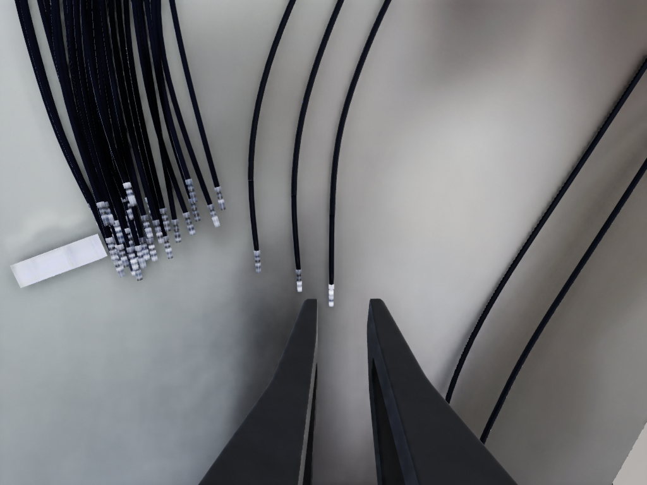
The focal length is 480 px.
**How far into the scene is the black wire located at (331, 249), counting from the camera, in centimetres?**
Approx. 15.6 centimetres.

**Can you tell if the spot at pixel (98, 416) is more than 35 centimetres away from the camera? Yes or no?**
No.

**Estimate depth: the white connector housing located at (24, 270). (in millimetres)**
Approx. 153 millimetres.

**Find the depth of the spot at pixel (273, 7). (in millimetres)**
Approx. 145 millimetres.

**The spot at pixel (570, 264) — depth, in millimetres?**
Approx. 159 millimetres.

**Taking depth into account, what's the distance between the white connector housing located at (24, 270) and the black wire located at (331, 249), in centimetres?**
Approx. 9.8 centimetres.

